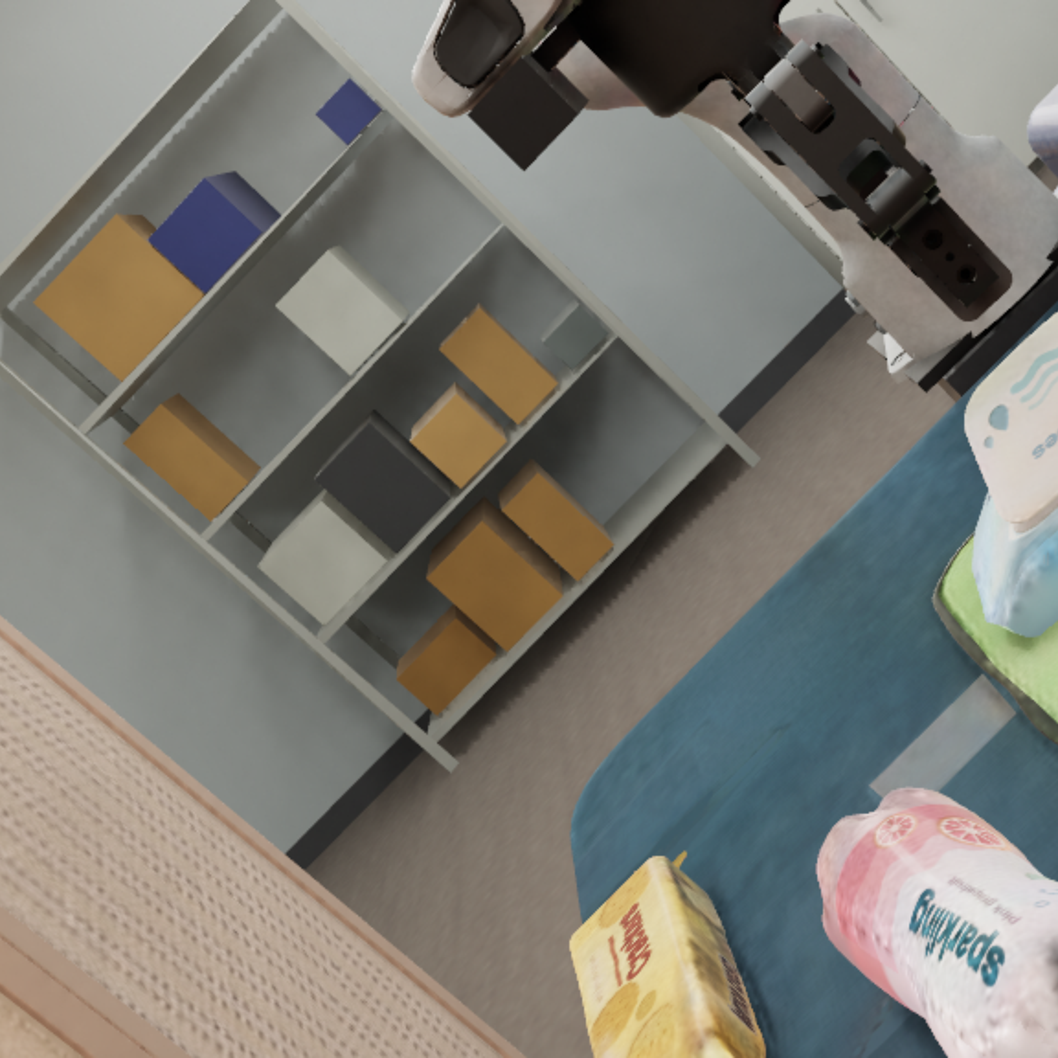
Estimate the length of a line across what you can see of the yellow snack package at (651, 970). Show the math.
True size ~ 6.8 cm
Opposite edges: (580, 989), (730, 951)
Size in the image = sqrt((730 - 580)**2 + (989 - 951)**2) = 155 px
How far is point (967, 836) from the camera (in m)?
0.525
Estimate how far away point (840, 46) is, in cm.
107.7
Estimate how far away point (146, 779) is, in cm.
134.9
